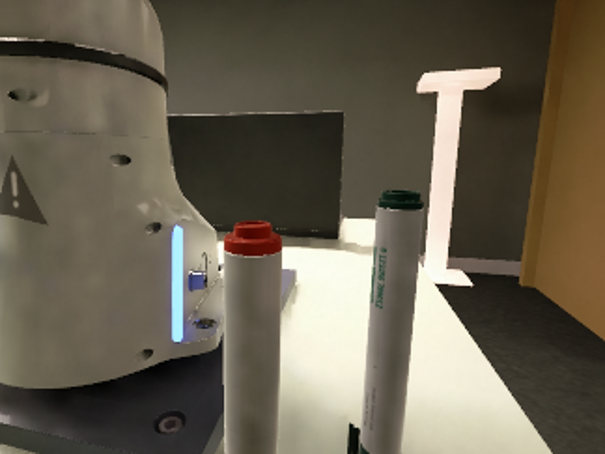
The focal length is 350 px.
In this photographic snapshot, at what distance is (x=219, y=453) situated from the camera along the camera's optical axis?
7.15 inches

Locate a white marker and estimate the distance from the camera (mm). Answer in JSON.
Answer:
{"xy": [258, 430], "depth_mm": 103}

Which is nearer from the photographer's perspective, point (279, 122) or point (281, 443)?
point (281, 443)

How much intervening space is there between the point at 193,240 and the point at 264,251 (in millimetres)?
180

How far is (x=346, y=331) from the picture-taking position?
326 millimetres

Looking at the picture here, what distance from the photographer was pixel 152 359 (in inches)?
8.10

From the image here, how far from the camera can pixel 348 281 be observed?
1.515 feet

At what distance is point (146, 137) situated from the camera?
0.21m

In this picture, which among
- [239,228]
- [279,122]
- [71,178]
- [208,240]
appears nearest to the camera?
[239,228]

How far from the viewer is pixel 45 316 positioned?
17.8cm

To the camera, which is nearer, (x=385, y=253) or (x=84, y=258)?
(x=385, y=253)

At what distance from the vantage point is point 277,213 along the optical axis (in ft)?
2.24

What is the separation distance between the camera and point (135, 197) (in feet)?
0.66

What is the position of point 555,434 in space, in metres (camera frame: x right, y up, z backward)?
(0.787, -0.670, -1.223)

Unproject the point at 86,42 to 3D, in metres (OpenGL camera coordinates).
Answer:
(-0.117, 0.097, -0.171)

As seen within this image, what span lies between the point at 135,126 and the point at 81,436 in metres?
0.17

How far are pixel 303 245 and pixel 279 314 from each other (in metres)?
0.54

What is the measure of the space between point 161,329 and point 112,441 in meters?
0.06
